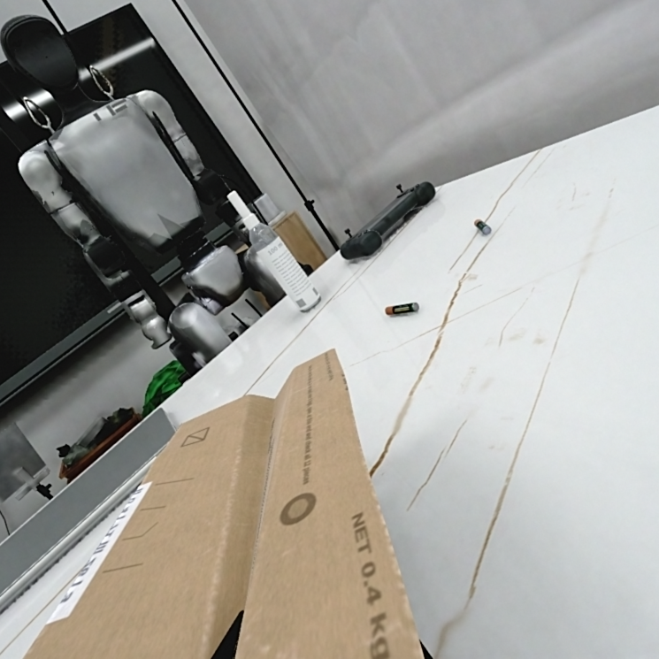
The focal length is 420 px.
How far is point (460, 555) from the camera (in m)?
0.211
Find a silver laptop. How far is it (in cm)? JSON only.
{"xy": [127, 468], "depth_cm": 54.6}
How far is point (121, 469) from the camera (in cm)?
55.7
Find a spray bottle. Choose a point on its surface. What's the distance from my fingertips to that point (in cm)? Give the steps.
Where the fingertips would meet: pixel (316, 615), depth ≈ 10.0 cm
Spray bottle: pixel (283, 267), depth ≈ 66.4 cm
Forward = object depth - fingertip depth = 66.4 - 10.0 = 56.4 cm
Right of the fingertips ≈ -4.2 cm
Down from the fingertips ≈ -15.2 cm
Straight-line distance = √(forward² + right² + down²) = √(56.4² + (-4.2)² + (-15.2)²) = 58.6 cm
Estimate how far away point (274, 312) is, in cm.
82.0
